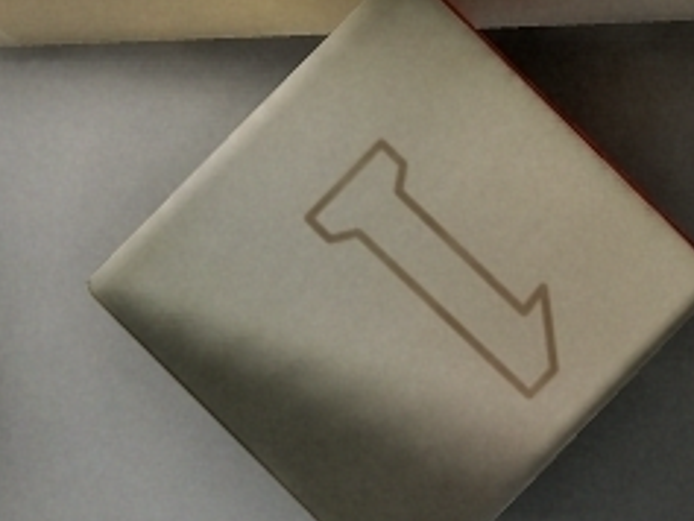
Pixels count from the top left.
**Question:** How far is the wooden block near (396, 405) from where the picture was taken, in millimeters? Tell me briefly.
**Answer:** I'd say 92 millimetres.

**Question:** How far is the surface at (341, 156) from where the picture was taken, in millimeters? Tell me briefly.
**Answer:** I'd say 92 millimetres.

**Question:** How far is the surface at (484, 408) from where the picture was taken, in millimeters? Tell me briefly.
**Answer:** I'd say 91 millimetres.

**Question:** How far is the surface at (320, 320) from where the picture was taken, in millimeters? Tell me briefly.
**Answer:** I'd say 92 millimetres.

